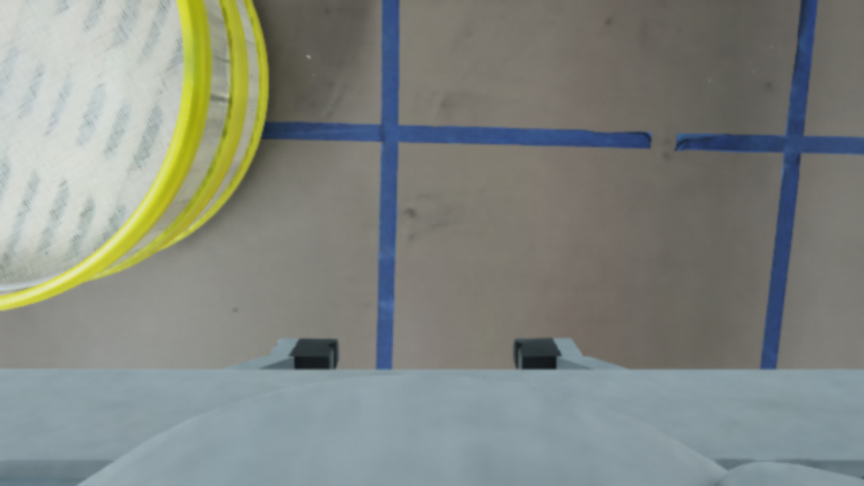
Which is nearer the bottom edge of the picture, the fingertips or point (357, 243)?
The fingertips.

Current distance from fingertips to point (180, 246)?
28.6 cm.

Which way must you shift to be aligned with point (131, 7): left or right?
Left.

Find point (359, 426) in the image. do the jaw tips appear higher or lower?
Higher.

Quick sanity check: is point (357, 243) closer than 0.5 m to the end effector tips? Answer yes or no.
Yes.

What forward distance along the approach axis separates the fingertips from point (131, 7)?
15.8 cm.

